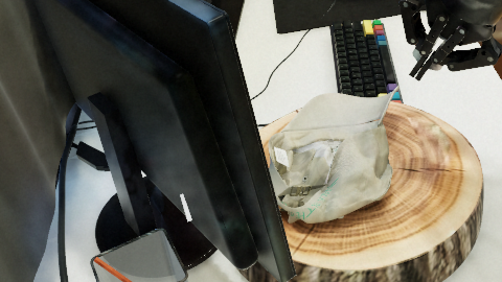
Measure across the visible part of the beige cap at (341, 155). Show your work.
Real size ≈ 15.0 cm
Endpoints: (269, 163), (388, 151)
Apparent size = √((388 − 269)² + (163 − 151)²) = 120 px
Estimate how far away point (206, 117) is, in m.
0.61
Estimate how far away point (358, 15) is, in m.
1.31
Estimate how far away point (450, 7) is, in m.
0.68
